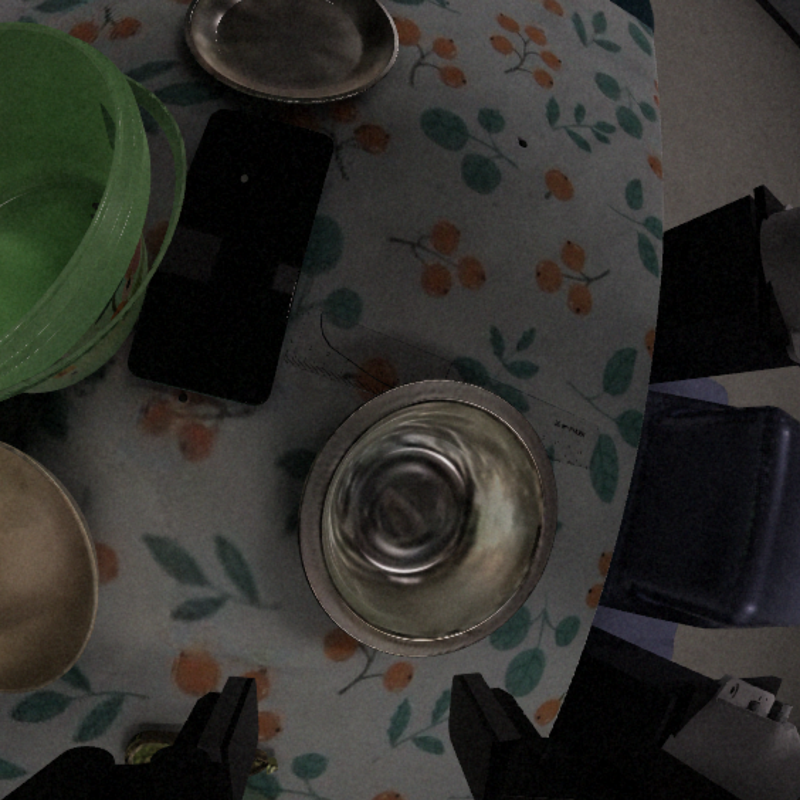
**Along the tool's pointing axis, how far past the tip is the black smartphone at 203,294? I need it in millimetres. Don't use digits.**
one hundred eighteen millimetres

**How much up or down, in gripper terms, separates the jaws' aim from the stainless steel bowl at 409,524? I need it in millimetres. Don't use digits.**
twenty-six millimetres up

**Left of the end effector or right of it, where's point 253,241?**
left

**Say whether the arm needs to shift left or right to align with the stainless steel bowl at 409,524.**
right

**How far must I translate sideways so my jaws align with the black smartphone at 203,294? I need it in millimetres. Don't use digits.**
seventy-one millimetres to the left

**gap between jaw tips and point 24,223? I need it in millimetres. Don't use digits.**
two hundred seventy-seven millimetres

